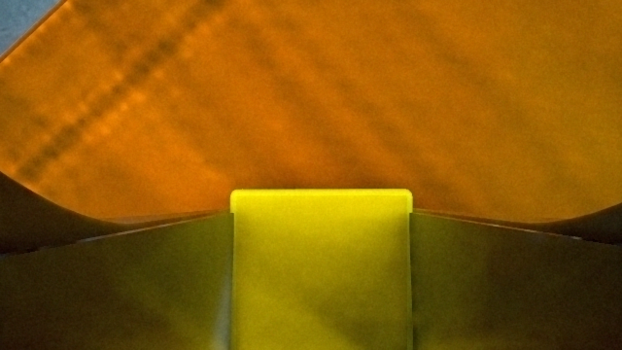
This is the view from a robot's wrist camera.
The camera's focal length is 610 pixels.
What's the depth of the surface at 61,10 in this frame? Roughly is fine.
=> 13 cm
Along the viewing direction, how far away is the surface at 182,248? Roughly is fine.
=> 7 cm
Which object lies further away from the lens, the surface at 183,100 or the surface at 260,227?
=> the surface at 183,100
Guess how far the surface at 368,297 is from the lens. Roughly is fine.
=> 10 cm
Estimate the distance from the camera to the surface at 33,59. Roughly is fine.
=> 13 cm
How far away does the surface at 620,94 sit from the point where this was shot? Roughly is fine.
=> 13 cm
